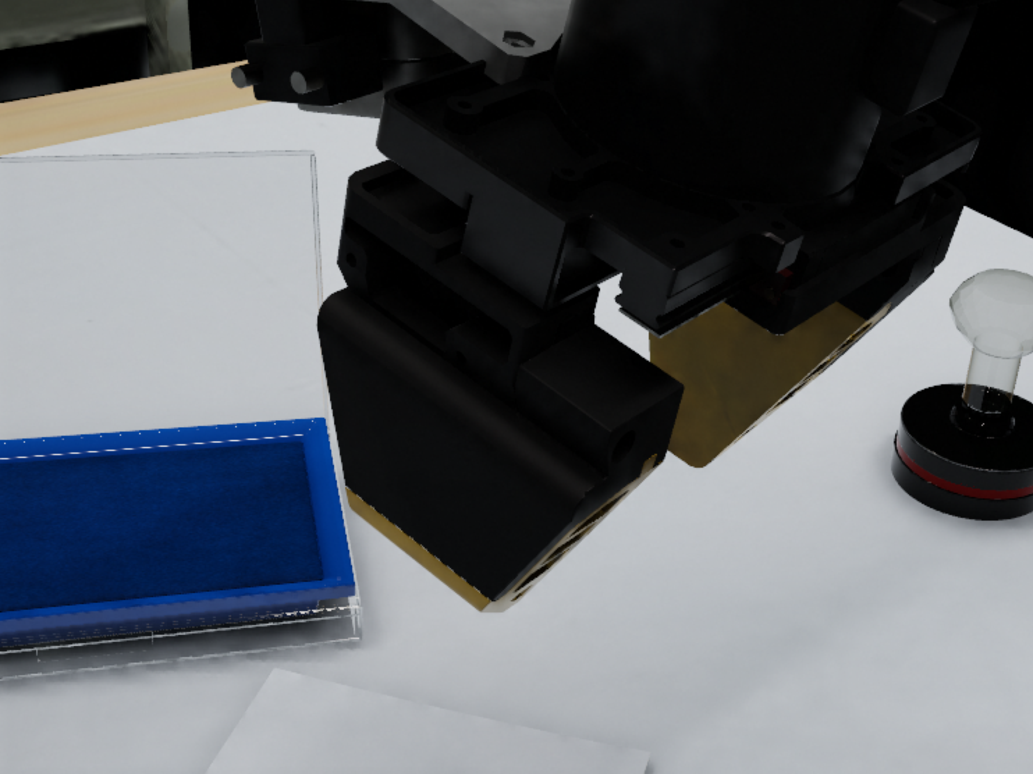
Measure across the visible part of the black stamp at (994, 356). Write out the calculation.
True size ≈ 7.2 cm
Endpoints: (967, 495), (1012, 270)
Size in pixels = √((1012 − 967)² + (495 − 270)²) = 229 px
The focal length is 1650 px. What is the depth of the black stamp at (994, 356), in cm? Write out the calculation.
Distance = focal length × true size / size in pixels = 1650 × 7.2 / 229 = 51.9 cm
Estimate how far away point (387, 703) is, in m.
0.424
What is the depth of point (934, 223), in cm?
31.9
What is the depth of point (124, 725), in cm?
41.2
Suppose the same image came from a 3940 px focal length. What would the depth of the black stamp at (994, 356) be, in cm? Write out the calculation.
Distance = focal length × true size / size in pixels = 3940 × 7.2 / 229 = 123.9 cm
